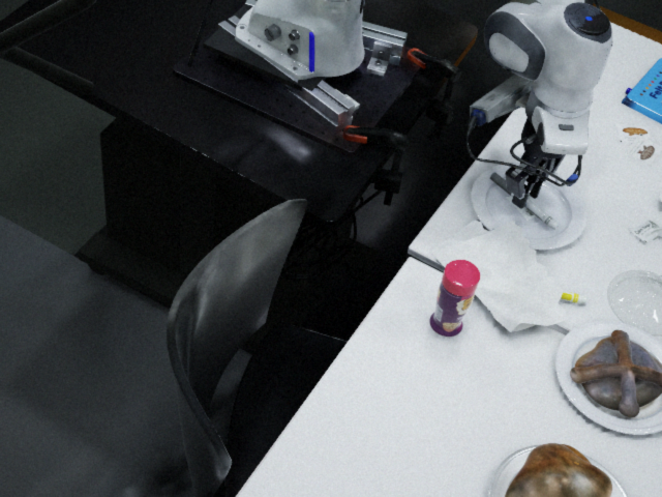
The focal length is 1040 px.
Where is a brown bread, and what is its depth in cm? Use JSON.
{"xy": [619, 373], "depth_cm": 144.0}
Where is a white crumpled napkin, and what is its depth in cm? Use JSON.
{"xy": [509, 264], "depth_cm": 157.8}
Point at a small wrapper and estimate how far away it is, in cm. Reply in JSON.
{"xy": [643, 231], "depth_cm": 167.2}
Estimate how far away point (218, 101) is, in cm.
175.5
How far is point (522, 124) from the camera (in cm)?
182.0
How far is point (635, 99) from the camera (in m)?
1.88
